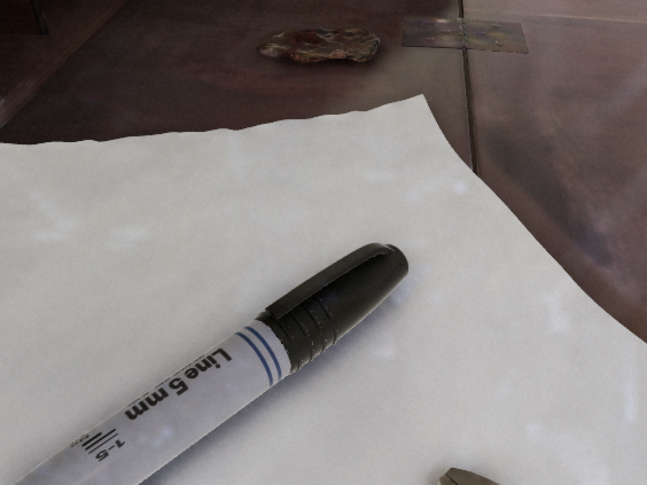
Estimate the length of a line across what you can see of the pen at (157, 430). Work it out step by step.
Real size: about 1.7 cm
Endpoints: (136, 398), (175, 456)
Size in the image = sqrt((175 - 136)^2 + (456 - 398)^2) = 70 px
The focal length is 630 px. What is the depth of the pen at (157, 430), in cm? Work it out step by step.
Distance = focal length * real size / size in the image = 630 * 1.7 / 70 = 15.3 cm
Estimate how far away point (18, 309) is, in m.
0.203
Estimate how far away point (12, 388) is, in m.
0.179
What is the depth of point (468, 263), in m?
0.217
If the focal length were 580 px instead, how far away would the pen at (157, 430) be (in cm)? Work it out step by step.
Distance = focal length * real size / size in the image = 580 * 1.7 / 70 = 14.1 cm
